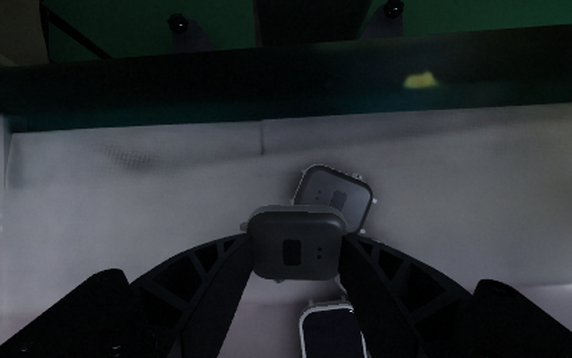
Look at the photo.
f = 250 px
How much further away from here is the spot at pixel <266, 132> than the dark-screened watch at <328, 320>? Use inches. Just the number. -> 0.9
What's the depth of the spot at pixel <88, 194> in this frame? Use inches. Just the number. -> 6.4
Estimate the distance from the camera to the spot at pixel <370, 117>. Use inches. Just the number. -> 6.8
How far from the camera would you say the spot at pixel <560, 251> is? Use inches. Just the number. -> 6.4
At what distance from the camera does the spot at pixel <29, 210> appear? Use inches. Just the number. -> 6.3
